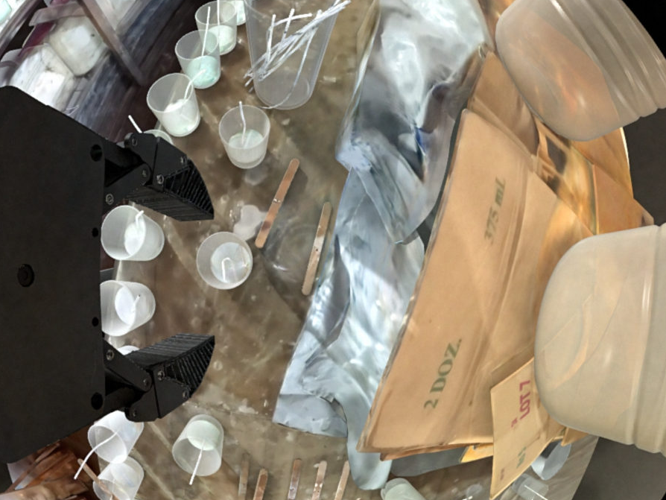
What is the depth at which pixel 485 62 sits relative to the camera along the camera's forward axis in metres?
0.224

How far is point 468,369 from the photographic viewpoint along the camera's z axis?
230 mm

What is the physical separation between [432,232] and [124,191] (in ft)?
0.598

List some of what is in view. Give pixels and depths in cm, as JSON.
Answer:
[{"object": "plastic bag", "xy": [410, 112], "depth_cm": 24.9}, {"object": "grey plastic sheet", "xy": [316, 419], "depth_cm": 33.8}]

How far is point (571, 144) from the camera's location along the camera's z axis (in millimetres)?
335

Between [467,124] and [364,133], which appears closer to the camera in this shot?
[467,124]

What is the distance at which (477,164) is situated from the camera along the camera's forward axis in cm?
21.2

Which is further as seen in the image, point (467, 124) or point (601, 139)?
point (601, 139)

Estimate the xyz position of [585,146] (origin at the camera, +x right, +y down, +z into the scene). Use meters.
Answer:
(0.428, -0.176, 0.349)

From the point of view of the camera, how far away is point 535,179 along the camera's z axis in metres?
0.270

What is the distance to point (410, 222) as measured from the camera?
28.4cm

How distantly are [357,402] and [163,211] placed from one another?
0.286 metres

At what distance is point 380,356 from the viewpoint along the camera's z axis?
0.285 metres

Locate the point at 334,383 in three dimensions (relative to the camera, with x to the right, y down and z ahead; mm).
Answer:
(2, 161, 333)

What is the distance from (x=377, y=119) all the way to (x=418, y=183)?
87 mm

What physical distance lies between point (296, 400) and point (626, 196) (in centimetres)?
67.0

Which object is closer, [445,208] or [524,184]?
[445,208]

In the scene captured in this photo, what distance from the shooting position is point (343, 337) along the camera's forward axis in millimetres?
320
